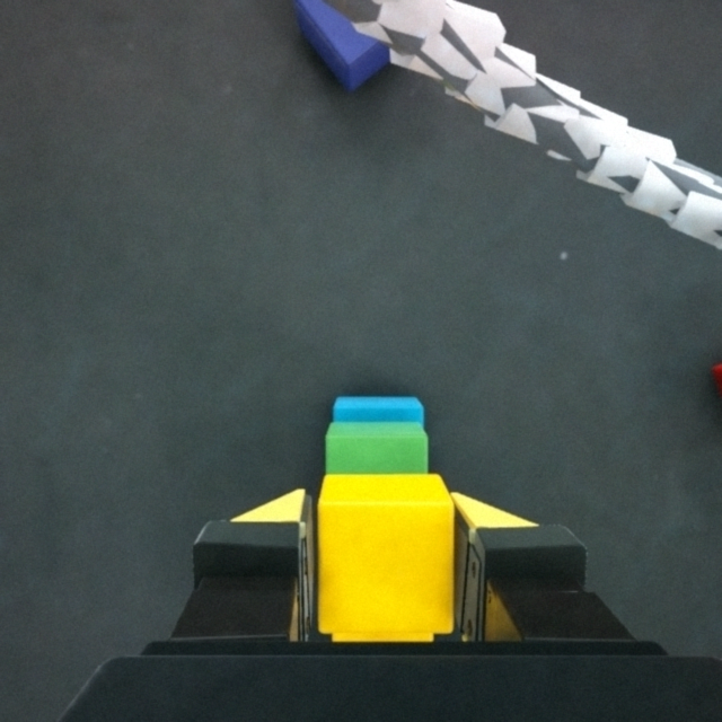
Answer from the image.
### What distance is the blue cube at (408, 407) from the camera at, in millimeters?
253 millimeters

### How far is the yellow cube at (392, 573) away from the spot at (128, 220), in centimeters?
18 centimeters

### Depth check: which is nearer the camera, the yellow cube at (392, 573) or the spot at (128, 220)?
the yellow cube at (392, 573)

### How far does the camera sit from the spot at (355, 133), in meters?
0.28 meters

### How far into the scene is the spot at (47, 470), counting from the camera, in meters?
0.28 meters

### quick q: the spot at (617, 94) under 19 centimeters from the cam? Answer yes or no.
no

